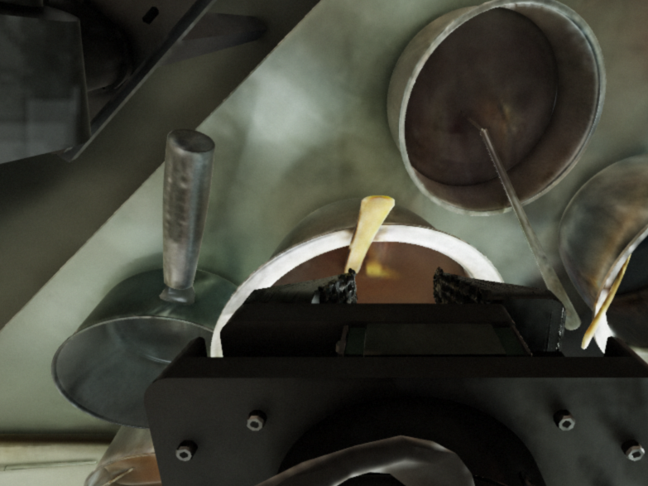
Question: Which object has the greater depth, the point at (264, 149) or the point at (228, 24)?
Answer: The point at (228, 24)

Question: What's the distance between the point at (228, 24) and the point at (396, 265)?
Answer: 569 millimetres

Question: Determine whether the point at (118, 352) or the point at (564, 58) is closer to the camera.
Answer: The point at (564, 58)

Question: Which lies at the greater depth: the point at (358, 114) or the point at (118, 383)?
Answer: The point at (118, 383)

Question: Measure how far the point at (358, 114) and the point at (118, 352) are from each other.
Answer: 422 millimetres

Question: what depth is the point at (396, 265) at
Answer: 323 millimetres

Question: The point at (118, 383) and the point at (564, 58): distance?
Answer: 605 millimetres

